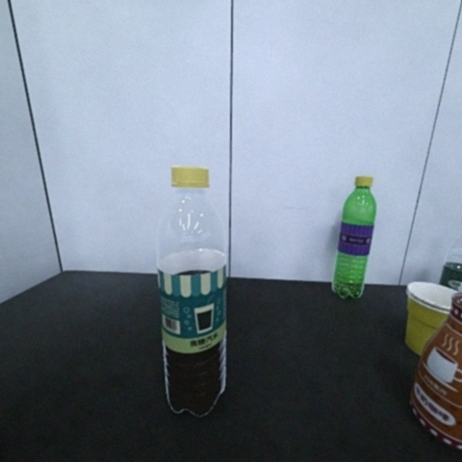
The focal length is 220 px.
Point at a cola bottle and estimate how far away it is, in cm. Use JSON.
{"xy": [203, 358], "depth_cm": 19.8}
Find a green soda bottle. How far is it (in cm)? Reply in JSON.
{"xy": [352, 269], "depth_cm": 42.5}
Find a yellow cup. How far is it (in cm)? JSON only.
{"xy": [443, 298], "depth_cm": 32.6}
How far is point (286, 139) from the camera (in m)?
0.447
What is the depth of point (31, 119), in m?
0.445
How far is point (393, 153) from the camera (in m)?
0.449
